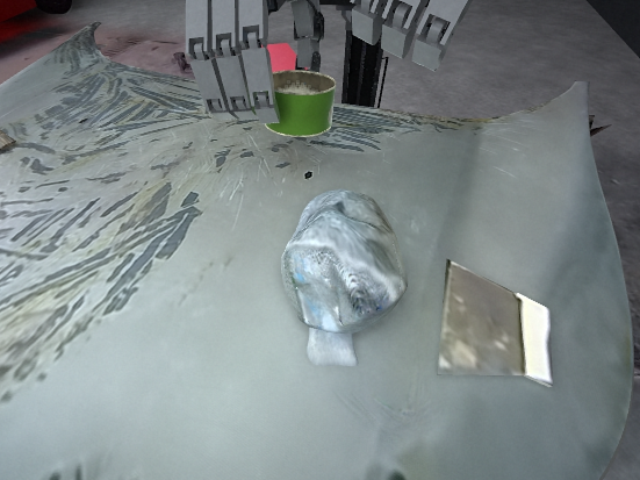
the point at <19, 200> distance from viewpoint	40 centimetres
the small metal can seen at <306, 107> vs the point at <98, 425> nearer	The point at <98, 425>
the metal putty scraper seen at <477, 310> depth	33 centimetres
